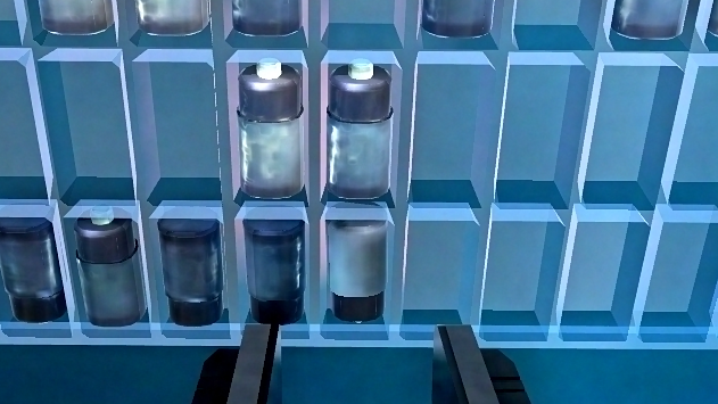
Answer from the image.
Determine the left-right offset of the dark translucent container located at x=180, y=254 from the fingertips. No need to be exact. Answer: About 3 cm to the left.
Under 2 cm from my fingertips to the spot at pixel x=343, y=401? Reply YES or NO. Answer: NO.
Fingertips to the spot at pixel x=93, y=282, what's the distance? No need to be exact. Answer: The fingertips are 6 cm from the spot at pixel x=93, y=282.
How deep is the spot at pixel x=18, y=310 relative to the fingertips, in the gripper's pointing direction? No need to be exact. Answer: 1 cm or so.
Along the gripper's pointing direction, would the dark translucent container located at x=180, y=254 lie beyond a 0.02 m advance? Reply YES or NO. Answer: NO.
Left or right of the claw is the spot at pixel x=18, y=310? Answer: Going by the photo, left.
